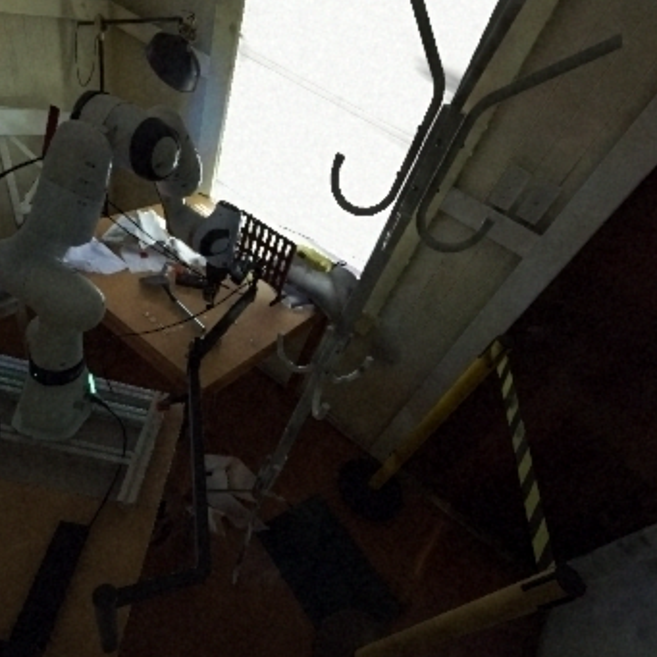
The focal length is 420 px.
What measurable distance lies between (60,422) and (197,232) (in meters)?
0.61

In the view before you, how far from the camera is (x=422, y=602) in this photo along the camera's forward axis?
1.67m

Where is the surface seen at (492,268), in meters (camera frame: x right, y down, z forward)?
(0.547, -0.164, 1.641)

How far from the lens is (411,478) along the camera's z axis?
7.074ft

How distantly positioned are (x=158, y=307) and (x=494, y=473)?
1613mm

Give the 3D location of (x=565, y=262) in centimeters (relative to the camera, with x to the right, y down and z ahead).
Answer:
(71.8, -16.1, 151.1)

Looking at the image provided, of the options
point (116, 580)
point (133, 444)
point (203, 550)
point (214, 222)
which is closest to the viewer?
point (203, 550)

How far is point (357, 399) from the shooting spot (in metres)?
2.15

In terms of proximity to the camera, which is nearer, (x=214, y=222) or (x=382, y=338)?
(x=214, y=222)

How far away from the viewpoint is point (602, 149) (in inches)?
55.34

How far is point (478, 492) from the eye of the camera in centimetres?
199.5

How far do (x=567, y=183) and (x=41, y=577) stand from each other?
1722mm

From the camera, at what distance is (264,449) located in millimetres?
1977

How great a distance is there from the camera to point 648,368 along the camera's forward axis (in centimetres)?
151.9

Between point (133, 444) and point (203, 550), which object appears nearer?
point (203, 550)

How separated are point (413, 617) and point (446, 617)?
72.6 cm

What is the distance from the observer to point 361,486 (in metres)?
1.97
